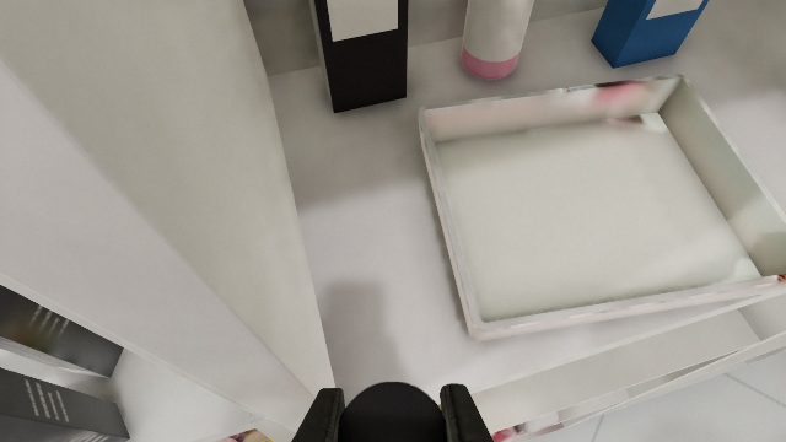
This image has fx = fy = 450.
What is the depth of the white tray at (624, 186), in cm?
30.1
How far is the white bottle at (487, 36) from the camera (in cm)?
36.8
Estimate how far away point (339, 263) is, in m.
0.307
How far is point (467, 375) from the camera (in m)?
0.268
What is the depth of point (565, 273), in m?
0.297
